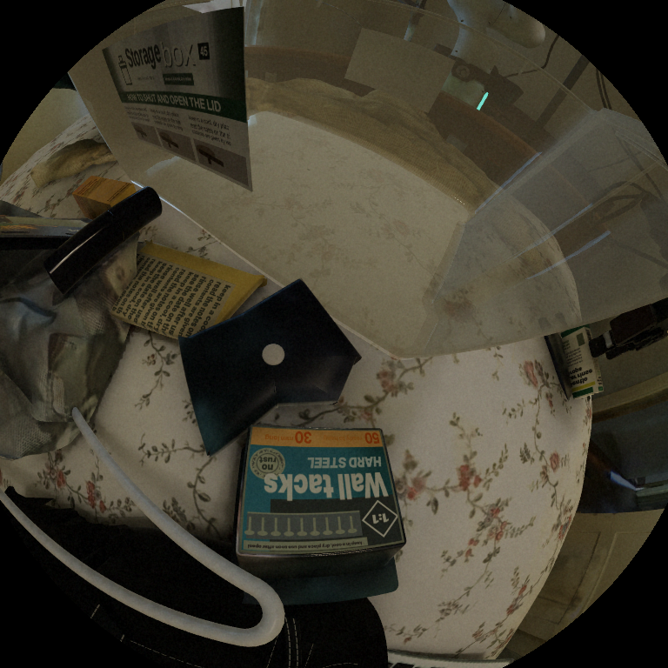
Prompt: Find the real distance, not the image one, between the white hanger at pixel (133, 492) and the beige cloth at pixel (102, 156). Answer in a sentence.
Response: It's about 52.5 cm.

Prompt: What's the distance to the point at (249, 558) from the camera position? Tell me briefly.
Response: Estimated at 8.3 cm.

Prompt: I want to know how far the glossy black cylinder at pixel (94, 245) is from the camera. Answer in a sentence.
Response: It's 12.8 cm away.

Prompt: What's the distance to the point at (207, 425) from the camera position? Answer in a sentence.
Response: That's 13.1 cm.

Prompt: Which is the far one, the yellow packet at pixel (162, 291) or the beige cloth at pixel (102, 156)? Answer in a sentence.
Response: The beige cloth is further.

Prompt: Is the teal package at pixel (291, 523) nearer to the camera than the dark pouch at pixel (294, 342), or the other way round? Answer in a sentence.
Response: The teal package is nearer the lens.

Prompt: Can you tell how far the white hanger at pixel (133, 492) is from the camera? Answer in a sentence.
Response: It's roughly 8.4 cm from the lens.

